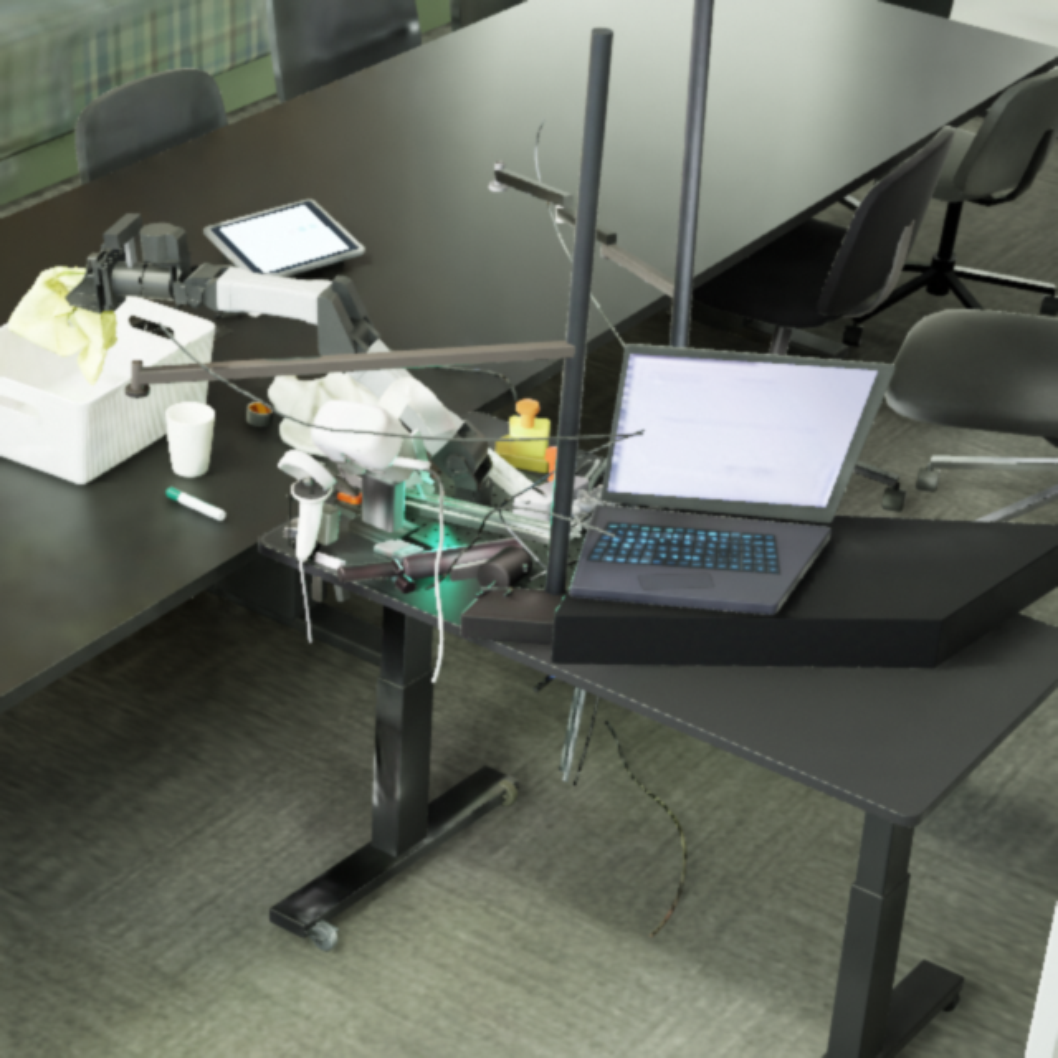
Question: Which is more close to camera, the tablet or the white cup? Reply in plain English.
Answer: The closer one is the white cup.

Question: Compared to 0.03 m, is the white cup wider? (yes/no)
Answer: Yes.

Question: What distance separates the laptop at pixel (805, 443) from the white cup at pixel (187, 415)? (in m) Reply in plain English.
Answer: Approximately 1.08 m.

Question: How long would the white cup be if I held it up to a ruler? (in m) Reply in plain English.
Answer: My estimate is 0.13 m.

